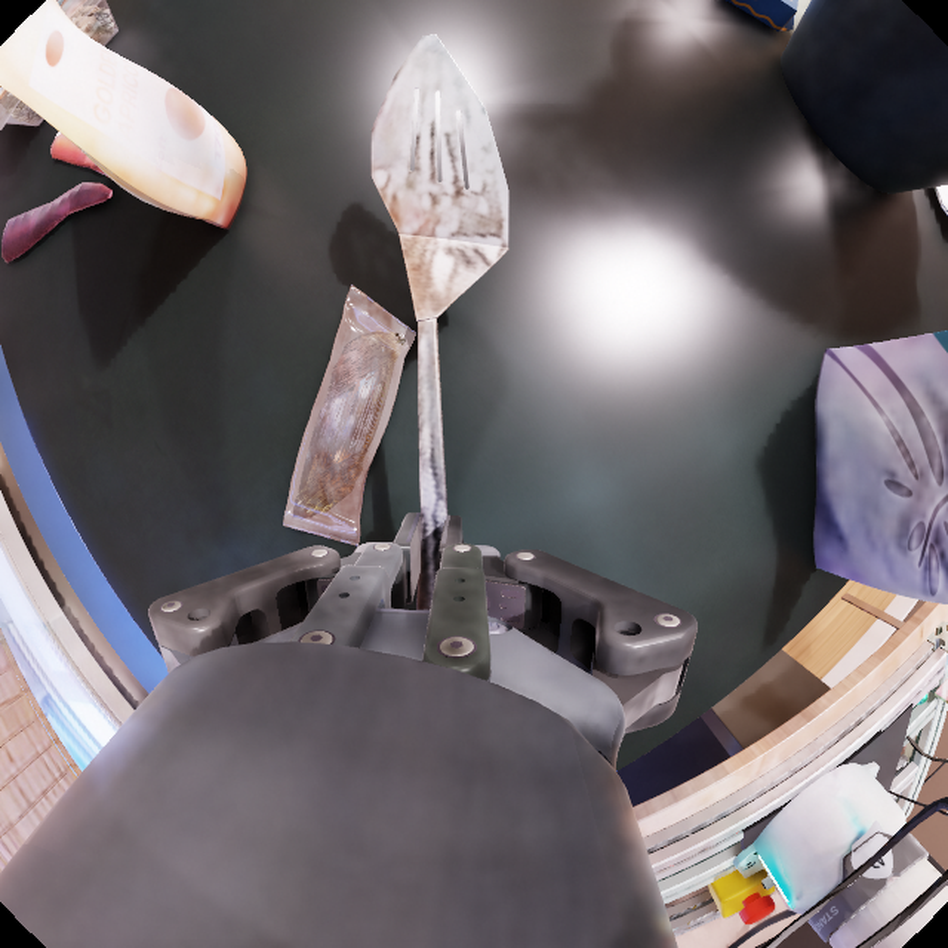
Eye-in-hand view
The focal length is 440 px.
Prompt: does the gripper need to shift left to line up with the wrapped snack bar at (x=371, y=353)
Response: yes

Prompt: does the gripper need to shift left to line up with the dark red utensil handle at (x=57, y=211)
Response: yes

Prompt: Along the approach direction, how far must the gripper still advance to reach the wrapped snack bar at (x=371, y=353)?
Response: The wrapped snack bar at (x=371, y=353): 0.048 meters.

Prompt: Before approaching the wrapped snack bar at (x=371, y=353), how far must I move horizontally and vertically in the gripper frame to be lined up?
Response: Move 0.035 meters left and 0.077 meters up.

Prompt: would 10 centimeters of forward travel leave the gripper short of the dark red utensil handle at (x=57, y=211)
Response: no

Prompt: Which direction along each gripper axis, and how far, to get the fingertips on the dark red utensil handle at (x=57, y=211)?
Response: Move 0.318 meters left, 0.229 meters up and 0.064 meters forward.

